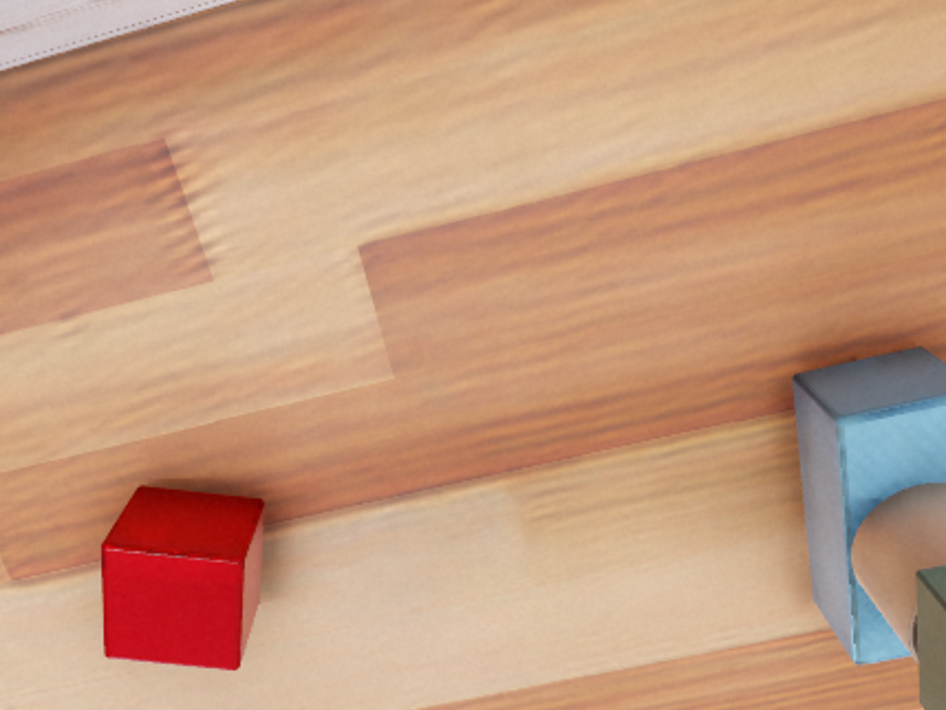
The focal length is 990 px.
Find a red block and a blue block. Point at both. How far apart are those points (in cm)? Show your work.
Red block: pixel (166, 552), depth ~ 20.6 cm
Blue block: pixel (847, 437), depth ~ 19.5 cm
Offset in the image plane ~ 13.9 cm
Depth offset = 20.6 - 19.5 = 1.1 cm
Straight-line distance = sqrt(offset in the image plane**2 + depth offset**2) = sqrt(13.9**2 + 1.1**2) = 13.9 cm
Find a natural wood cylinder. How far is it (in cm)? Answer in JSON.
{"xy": [891, 545], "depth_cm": 19.0}
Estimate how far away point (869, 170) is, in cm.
20.0
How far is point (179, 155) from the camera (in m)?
0.200
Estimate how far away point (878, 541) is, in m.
0.194
